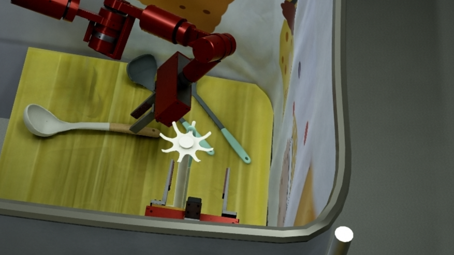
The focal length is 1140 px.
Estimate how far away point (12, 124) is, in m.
2.656
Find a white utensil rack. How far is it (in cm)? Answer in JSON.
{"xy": [184, 140], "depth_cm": 213.7}
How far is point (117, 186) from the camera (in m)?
2.570
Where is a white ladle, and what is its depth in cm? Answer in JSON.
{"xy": [46, 119], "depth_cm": 266.3}
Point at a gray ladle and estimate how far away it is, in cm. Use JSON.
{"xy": [142, 65], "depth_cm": 278.3}
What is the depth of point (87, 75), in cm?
277.5
